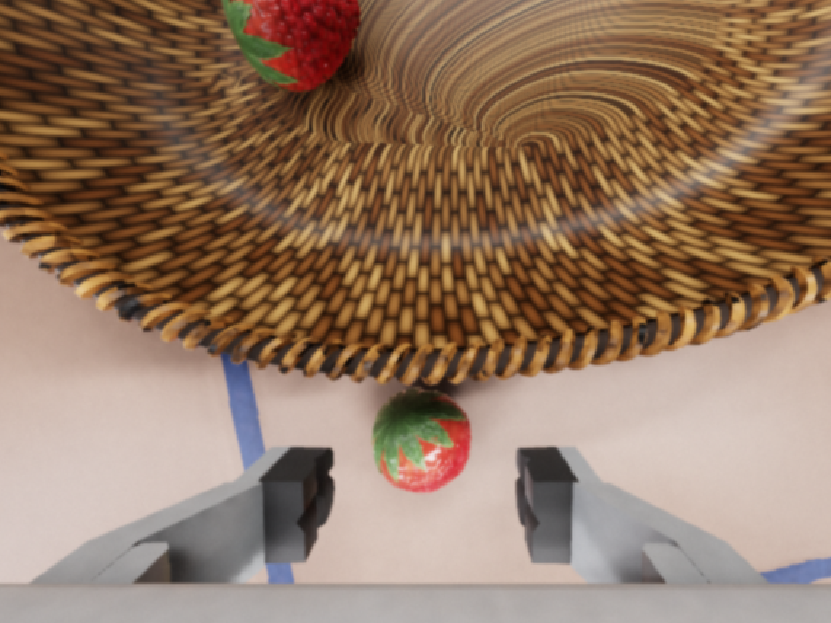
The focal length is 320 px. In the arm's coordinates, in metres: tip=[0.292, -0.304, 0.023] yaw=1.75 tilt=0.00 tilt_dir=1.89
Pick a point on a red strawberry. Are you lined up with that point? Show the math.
Red strawberry: at (424, 431)
Spot straight below the gripper: (426, 460)
Error right in the picture ~ -0.001 m
Error up in the picture ~ 0.008 m
Picture right, in the arm's axes = (cos(yaw), sin(yaw)) = (cos(1.75), sin(1.75)) = (-0.178, 0.984)
Picture up, in the arm's axes = (-sin(yaw), cos(yaw)) = (-0.984, -0.178)
Move = error right * picture right + error up * picture up = -0.001 * (-0.178, 0.984) + 0.008 * (-0.984, -0.178) = (-0.008, -0.002) m
New position = tip + move = (0.292, -0.304) + (-0.008, -0.002) = (0.284, -0.306) m
Distance to move = sqrt((-0.008)**2 + (-0.002)**2) = 0.008 m
Lined up (within 0.02 m)? 0.008 < 0.02, so yes
